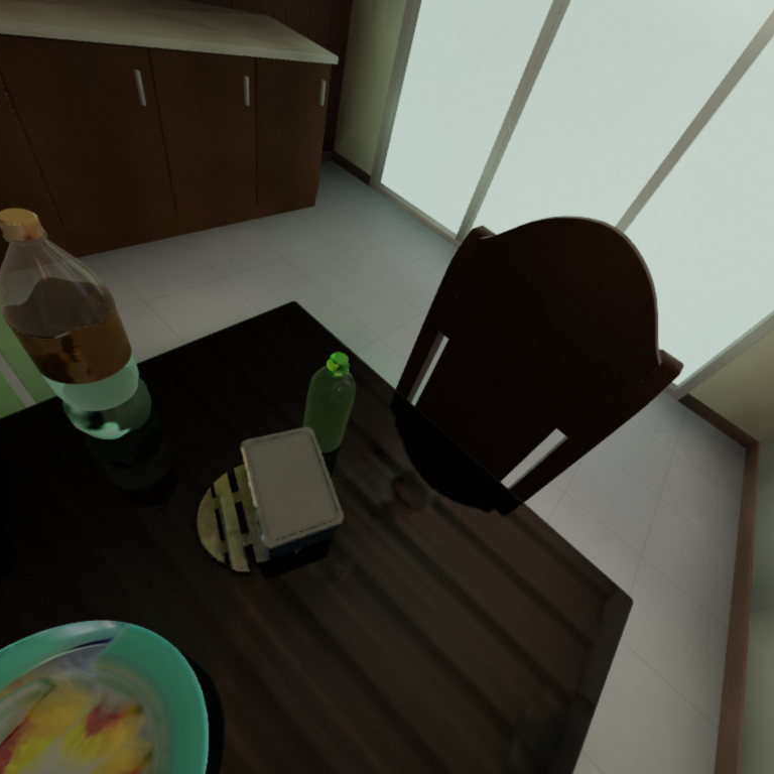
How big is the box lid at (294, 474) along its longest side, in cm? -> 16.8
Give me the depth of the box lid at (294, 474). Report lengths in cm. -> 57.0
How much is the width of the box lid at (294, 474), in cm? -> 11.3
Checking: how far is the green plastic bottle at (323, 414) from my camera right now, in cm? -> 60.2
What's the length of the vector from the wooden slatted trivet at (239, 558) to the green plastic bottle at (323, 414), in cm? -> 23.6
